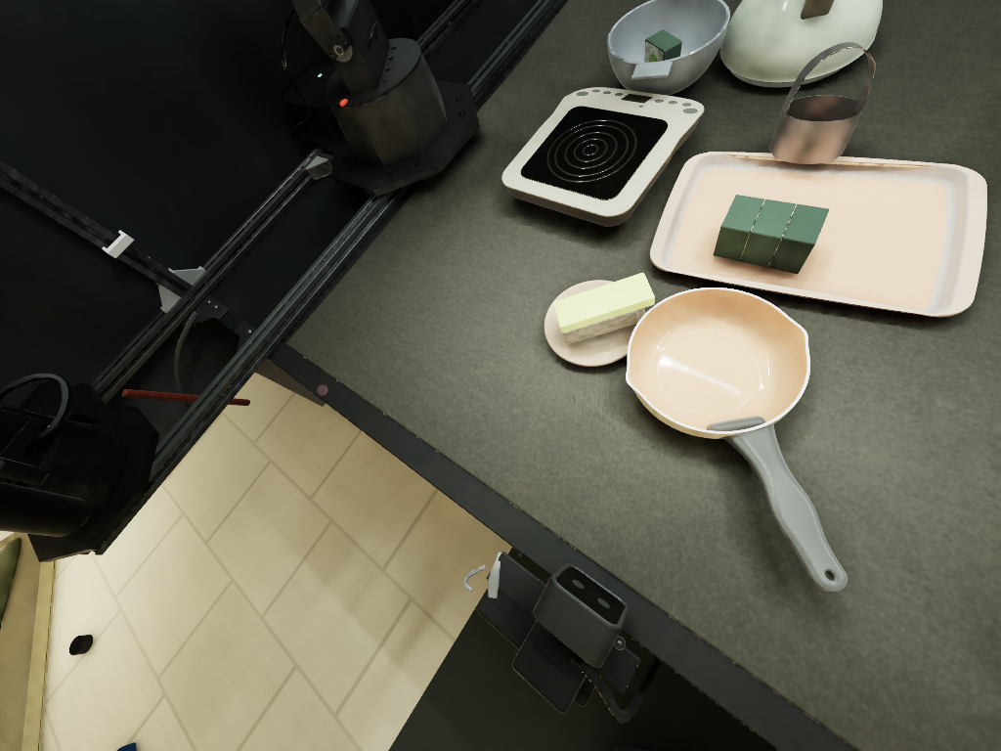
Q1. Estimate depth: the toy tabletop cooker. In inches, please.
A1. 15.9 inches

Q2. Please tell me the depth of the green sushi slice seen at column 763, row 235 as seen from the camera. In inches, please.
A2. 12.2 inches

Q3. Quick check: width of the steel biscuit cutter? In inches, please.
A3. 2.3 inches

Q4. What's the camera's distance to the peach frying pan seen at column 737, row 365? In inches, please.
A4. 12.2 inches

